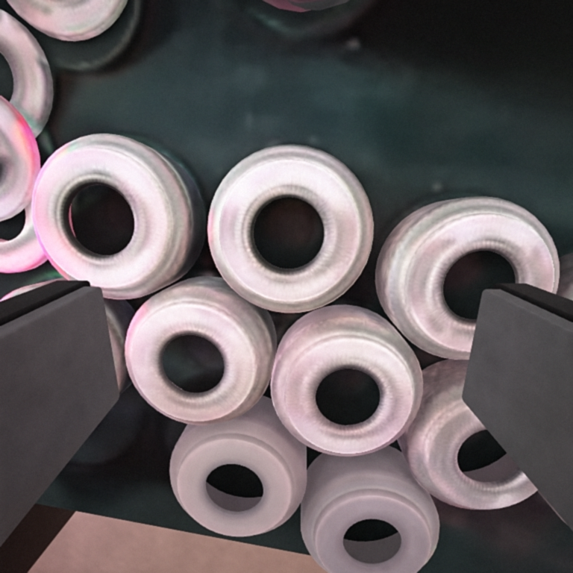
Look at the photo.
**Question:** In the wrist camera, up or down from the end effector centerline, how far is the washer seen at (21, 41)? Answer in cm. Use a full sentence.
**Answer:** Looking through the wrist camera, the vertical separation between the gripper's forward line and the washer seen at (21, 41) is 9.3 centimeters up.

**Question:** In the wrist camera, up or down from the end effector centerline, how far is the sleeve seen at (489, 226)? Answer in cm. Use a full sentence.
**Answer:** Looking through the wrist camera, the vertical separation between the gripper's forward line and the sleeve seen at (489, 226) is 2.0 centimeters up.

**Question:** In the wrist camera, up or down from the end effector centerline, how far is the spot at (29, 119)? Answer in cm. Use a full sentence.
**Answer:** Looking through the wrist camera, the vertical separation between the gripper's forward line and the spot at (29, 119) is 6.2 centimeters up.

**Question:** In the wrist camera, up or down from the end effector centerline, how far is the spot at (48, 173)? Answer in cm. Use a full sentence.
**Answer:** Looking through the wrist camera, the vertical separation between the gripper's forward line and the spot at (48, 173) is 3.9 centimeters up.

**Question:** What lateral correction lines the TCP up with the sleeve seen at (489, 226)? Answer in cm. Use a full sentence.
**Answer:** I need to move sideways to line up with the sleeve seen at (489, 226), and the move is 7.4 centimeters right.

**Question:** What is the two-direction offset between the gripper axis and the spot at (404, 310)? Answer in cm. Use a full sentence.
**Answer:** In the gripper's own frame, pointing the fingers straight at the spot at (404, 310) calls for a shift of 4.7 centimeters right and 1.5 centimeters down.

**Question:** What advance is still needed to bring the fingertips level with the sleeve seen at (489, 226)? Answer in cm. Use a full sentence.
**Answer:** The approach depth from the fingertips to the sleeve seen at (489, 226) is about 5.7 centimeters.

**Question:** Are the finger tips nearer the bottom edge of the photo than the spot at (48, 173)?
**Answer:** Yes.

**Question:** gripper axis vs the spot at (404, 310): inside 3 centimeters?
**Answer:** No.

